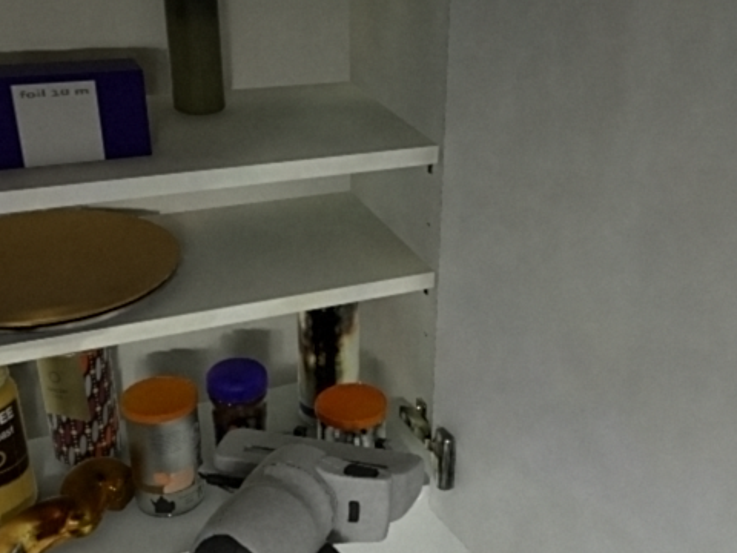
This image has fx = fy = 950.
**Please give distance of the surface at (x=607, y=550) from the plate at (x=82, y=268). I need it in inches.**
22.1 inches.

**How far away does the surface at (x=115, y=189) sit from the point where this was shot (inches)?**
32.7 inches.

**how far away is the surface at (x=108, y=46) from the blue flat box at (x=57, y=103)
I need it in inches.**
8.1 inches.

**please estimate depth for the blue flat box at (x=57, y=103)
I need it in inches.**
32.9 inches.

